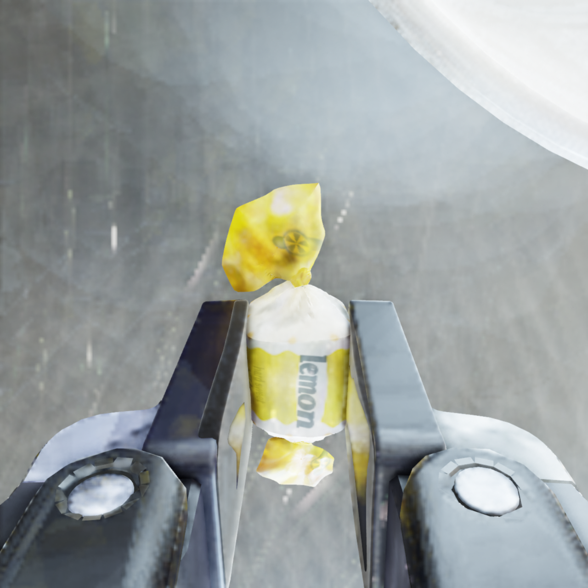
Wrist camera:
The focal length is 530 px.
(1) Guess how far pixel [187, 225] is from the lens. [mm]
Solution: Roughly 138 millimeters
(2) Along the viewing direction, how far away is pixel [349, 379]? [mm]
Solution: Roughly 75 millimeters
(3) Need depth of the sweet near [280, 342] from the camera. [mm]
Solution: Roughly 74 millimeters
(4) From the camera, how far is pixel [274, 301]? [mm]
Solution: Roughly 77 millimeters
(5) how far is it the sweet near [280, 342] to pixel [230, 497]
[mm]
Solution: Roughly 22 millimeters
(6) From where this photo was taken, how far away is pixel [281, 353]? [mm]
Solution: Roughly 75 millimeters
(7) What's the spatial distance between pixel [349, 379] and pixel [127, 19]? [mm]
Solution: Roughly 99 millimeters
